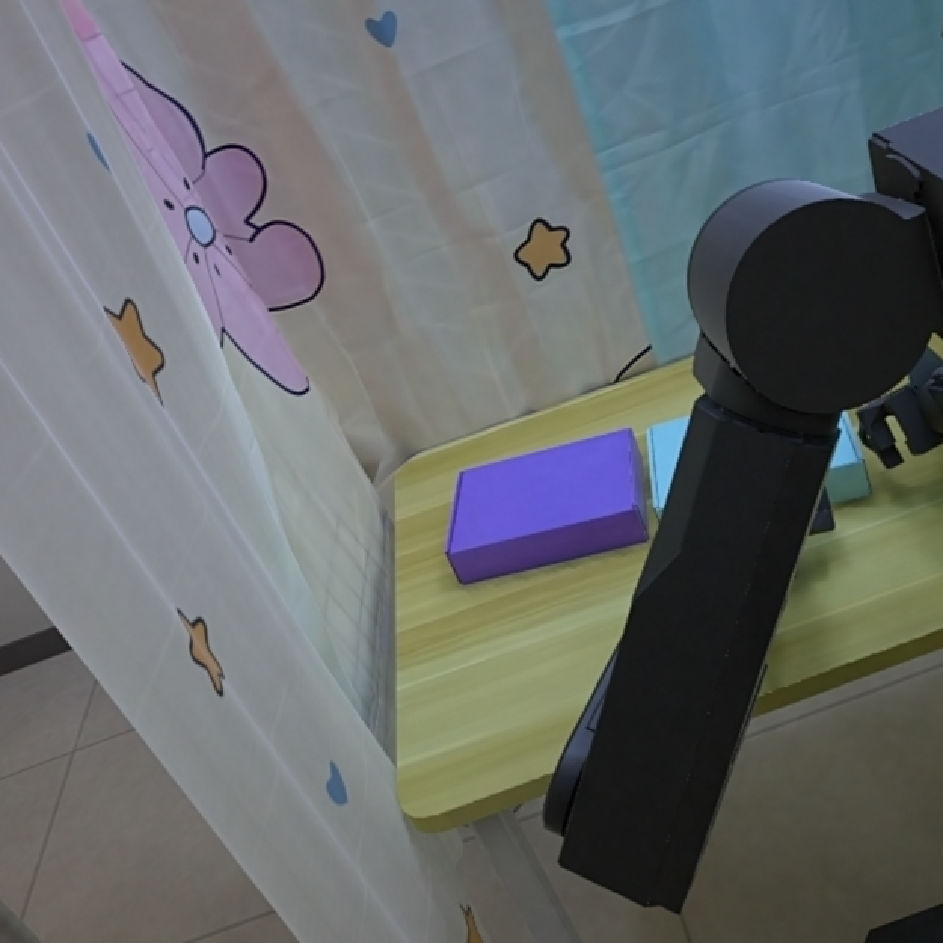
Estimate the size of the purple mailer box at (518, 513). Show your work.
Physical size ≈ 23.4 cm
Opposite edges: (448, 530), (645, 483)
Size in the image = √((645 - 448)² + (530 - 483)²) = 203 px
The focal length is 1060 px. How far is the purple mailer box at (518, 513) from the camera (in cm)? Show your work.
Depth = focal length · physical size / size in the image = 1060 · 23.4 / 203 = 122.2 cm
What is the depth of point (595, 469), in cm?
122.4
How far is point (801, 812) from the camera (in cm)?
166.5
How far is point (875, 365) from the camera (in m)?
0.586
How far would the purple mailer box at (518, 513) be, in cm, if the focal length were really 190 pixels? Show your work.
Depth = focal length · physical size / size in the image = 190 · 23.4 / 203 = 21.9 cm
